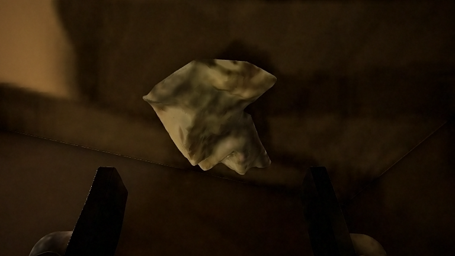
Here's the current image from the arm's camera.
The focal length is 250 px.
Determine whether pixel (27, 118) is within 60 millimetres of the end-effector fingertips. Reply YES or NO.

NO.

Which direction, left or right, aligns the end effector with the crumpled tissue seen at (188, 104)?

Left.

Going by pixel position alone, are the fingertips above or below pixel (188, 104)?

Below.

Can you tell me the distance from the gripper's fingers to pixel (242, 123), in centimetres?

3 centimetres.

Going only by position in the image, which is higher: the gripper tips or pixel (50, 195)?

The gripper tips.

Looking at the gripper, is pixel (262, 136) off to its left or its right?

Right.

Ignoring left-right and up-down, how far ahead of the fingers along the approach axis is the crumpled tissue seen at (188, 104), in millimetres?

15 millimetres.

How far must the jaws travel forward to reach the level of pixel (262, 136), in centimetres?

4 centimetres.

